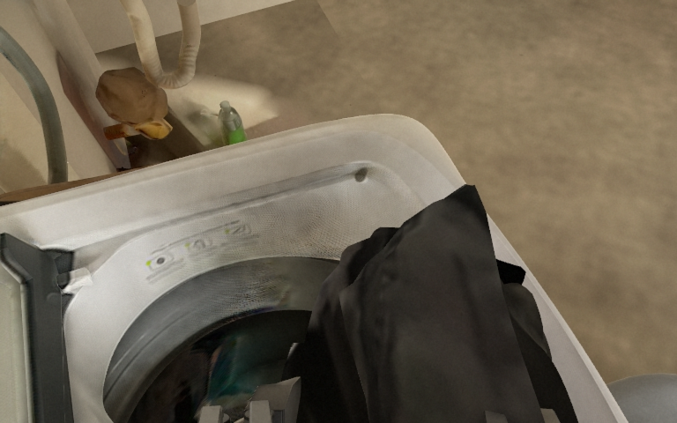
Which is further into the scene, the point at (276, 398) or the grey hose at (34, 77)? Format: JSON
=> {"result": "grey hose at (34, 77)"}
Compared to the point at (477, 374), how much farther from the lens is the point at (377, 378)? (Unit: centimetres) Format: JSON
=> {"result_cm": 2.3}
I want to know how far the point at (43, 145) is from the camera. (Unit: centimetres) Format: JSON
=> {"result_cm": 101.8}
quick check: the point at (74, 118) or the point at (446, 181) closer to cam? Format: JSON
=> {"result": "point at (446, 181)"}
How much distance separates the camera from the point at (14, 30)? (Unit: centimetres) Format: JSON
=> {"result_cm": 101.7}
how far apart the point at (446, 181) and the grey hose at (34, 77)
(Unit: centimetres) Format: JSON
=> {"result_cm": 62.5}
